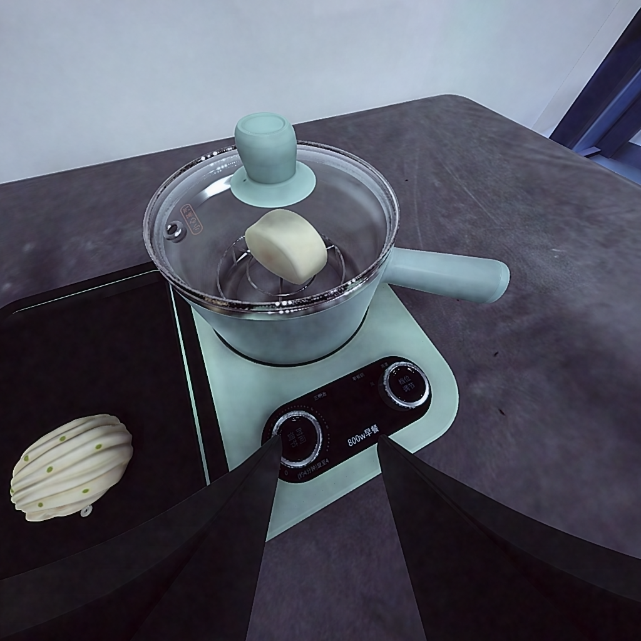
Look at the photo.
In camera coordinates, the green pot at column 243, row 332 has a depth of 13 cm.
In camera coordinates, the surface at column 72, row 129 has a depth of 38 cm.
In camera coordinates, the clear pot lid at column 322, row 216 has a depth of 12 cm.
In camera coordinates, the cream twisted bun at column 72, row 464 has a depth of 13 cm.
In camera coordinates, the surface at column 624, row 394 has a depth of 23 cm.
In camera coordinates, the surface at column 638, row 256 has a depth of 33 cm.
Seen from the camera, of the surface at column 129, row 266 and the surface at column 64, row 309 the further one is the surface at column 129, row 266.
